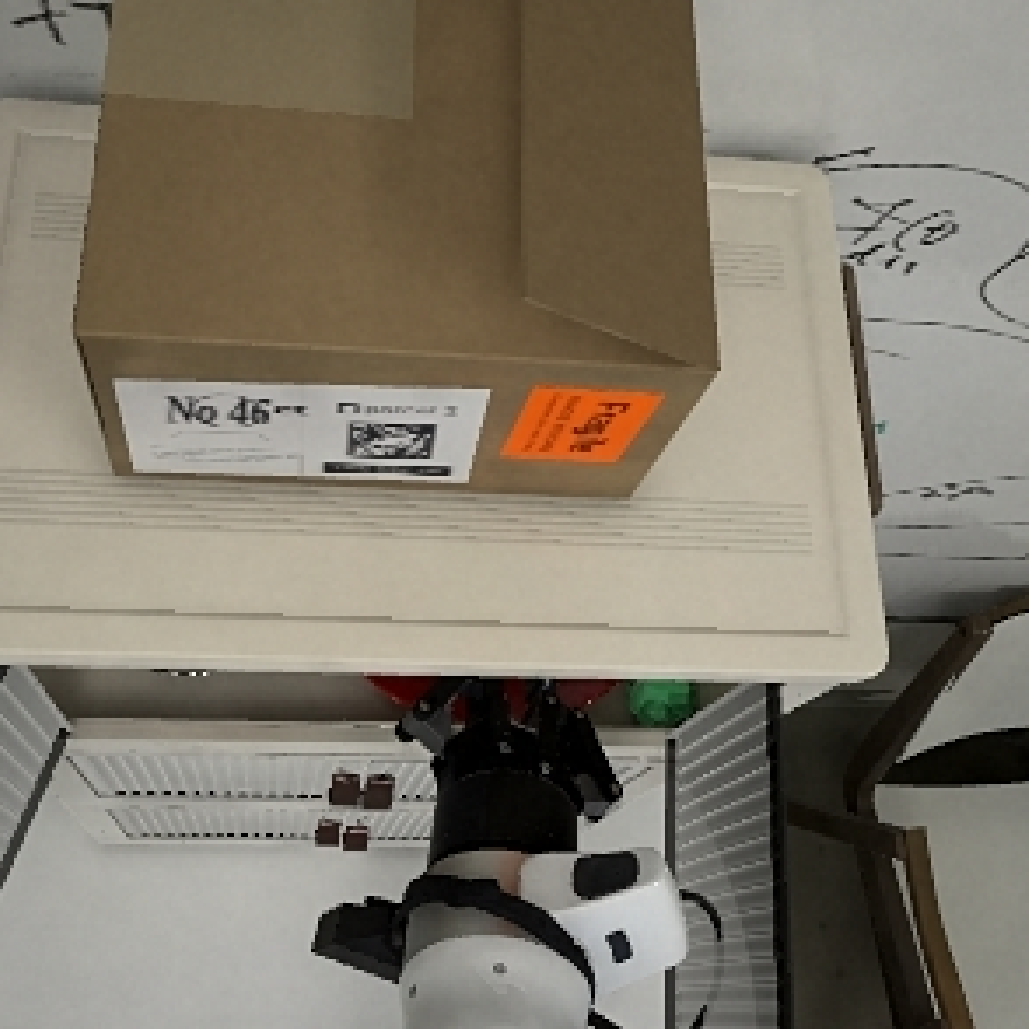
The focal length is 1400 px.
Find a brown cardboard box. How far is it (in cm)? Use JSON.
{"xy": [477, 141], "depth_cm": 58.8}
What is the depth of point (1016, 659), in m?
1.683
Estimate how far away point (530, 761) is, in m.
0.743
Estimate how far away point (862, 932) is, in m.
2.173
